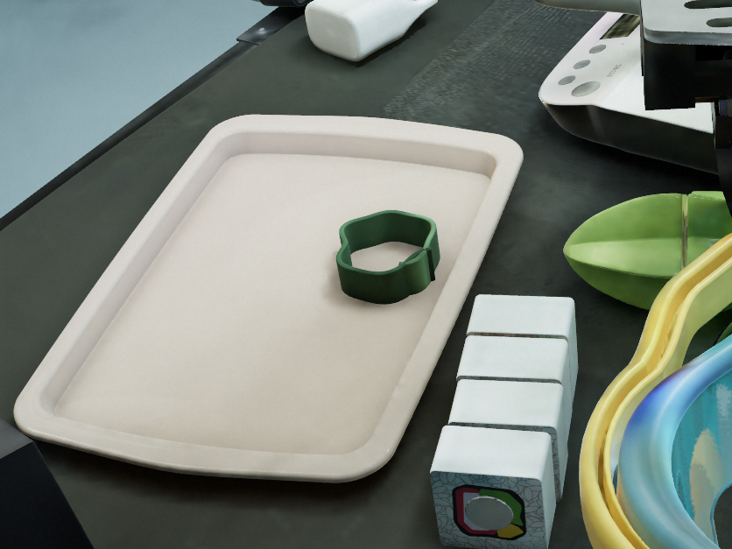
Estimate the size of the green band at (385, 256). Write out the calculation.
Real span ≈ 4.3 cm
Edges: (337, 263), (439, 250)
Span in the image = √((439 − 337)² + (263 − 250)²) = 103 px
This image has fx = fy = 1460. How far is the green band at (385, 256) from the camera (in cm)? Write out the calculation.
Distance = focal length × real span / span in the image = 1460 × 4.3 / 103 = 61.0 cm
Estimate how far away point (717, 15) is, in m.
0.435
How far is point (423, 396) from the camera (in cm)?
54.6
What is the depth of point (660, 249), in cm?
54.8
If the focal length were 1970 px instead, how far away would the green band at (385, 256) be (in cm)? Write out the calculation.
Distance = focal length × real span / span in the image = 1970 × 4.3 / 103 = 82.2 cm
